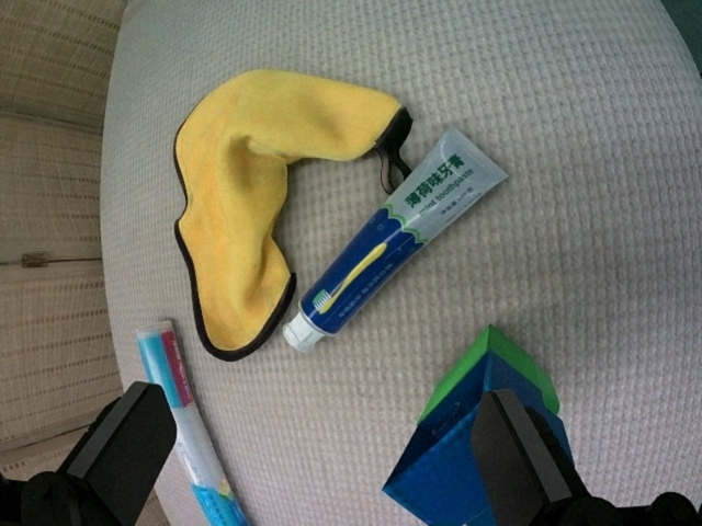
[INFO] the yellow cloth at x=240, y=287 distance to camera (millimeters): 266
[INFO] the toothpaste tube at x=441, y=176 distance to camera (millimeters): 207
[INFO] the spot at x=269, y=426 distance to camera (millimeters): 310
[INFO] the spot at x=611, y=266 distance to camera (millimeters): 185
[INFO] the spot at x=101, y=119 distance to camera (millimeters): 710
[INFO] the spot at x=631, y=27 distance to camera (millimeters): 157
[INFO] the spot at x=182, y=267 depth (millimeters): 349
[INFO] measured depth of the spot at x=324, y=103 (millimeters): 235
